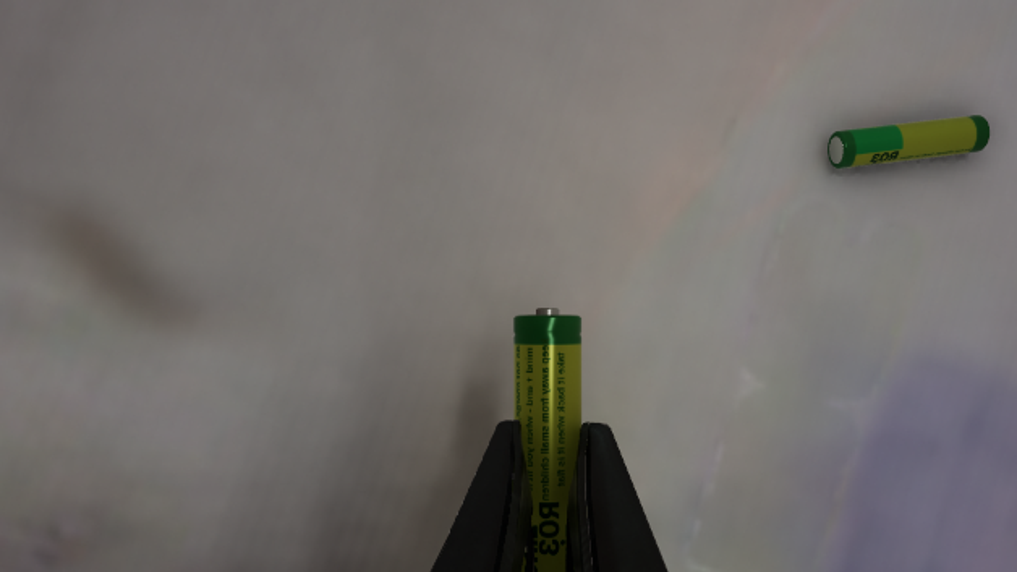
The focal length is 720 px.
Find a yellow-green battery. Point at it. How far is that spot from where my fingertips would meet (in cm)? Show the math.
Where the fingertips would meet: pixel (547, 454), depth ≈ 10.8 cm
Yellow-green battery: pixel (962, 136), depth ≈ 19.6 cm
Forward = object depth − fingertip depth = 19.6 − 10.8 = 8.8 cm
Right of the fingertips ≈ 11.2 cm
Down from the fingertips ≈ -6.9 cm
Total distance = √(forward² + right² + down²) = √(8.8² + 11.2² + (-6.9)²) = 15.8 cm
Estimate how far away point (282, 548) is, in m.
0.181
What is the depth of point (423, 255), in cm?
18.9
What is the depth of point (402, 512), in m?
0.185
